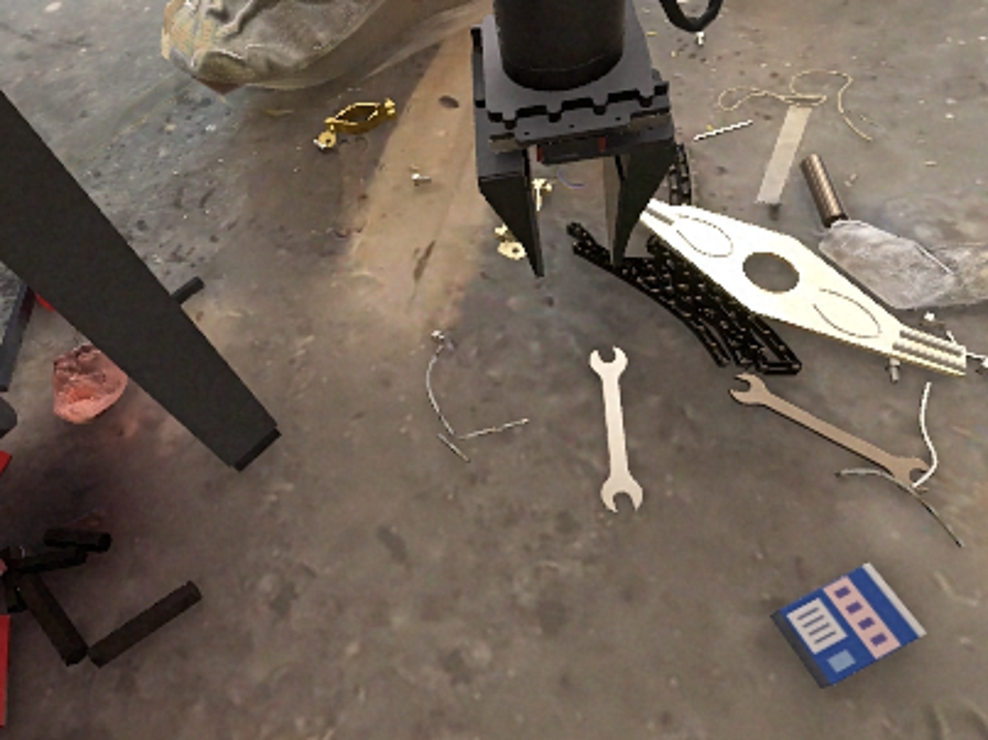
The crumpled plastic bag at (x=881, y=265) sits 44 centimetres from the camera.
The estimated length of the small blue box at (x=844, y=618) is 6 centimetres.
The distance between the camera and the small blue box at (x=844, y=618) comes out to 34 centimetres.
